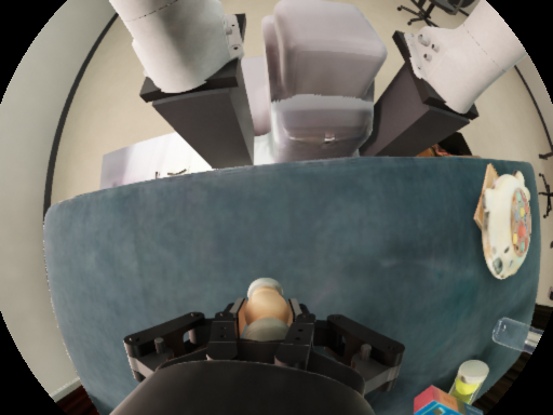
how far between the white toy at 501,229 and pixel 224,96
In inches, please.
Around 20.7 inches, point to point.
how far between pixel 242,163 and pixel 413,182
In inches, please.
Around 19.0 inches, point to point.
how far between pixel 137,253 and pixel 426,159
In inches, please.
Around 18.2 inches, point to point.
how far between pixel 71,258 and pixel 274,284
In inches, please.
Around 15.5 inches, point to point.
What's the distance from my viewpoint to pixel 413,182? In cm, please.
Roughly 25.3 centimeters.
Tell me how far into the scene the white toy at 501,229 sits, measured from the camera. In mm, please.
I'd estimate 193 millimeters.
